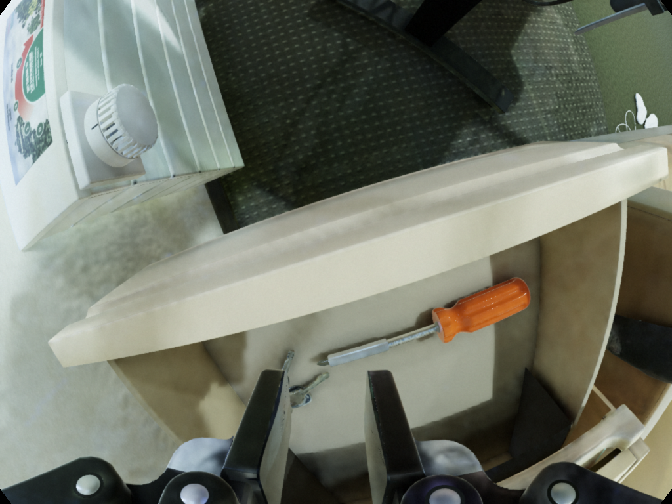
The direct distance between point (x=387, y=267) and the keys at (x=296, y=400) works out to 206mm.
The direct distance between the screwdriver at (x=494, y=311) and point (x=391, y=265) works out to 157mm.
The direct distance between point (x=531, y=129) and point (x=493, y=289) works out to 790mm.
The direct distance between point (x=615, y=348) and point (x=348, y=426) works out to 312mm.
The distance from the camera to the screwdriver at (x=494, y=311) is 196mm.
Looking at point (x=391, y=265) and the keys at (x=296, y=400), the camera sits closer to point (x=391, y=265).
